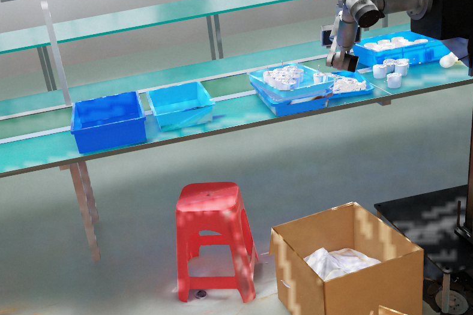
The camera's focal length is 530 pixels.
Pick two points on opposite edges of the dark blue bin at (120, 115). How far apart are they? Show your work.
Physical size ≈ 31.2 cm
Opposite edges: (70, 129), (145, 114)
Size in pixels = sqrt((145 - 70)^2 + (129 - 114)^2) = 76 px
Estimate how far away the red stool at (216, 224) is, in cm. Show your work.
Physical size ≈ 46.4 cm
Opposite edges: (215, 182), (218, 289)
Size in pixels = sqrt((218 - 215)^2 + (289 - 182)^2) = 107 px
Depth = focal length * physical size / size in pixels = 530 * 46.4 / 107 = 229.8 cm
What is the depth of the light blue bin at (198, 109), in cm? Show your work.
Physical size ≈ 27.0 cm
Opposite edges: (151, 111), (212, 99)
Size in pixels = sqrt((212 - 151)^2 + (111 - 99)^2) = 62 px
Depth = focal length * physical size / size in pixels = 530 * 27.0 / 62 = 230.8 cm
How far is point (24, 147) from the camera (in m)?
2.379
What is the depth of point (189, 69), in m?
3.177
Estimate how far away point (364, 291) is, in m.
1.868
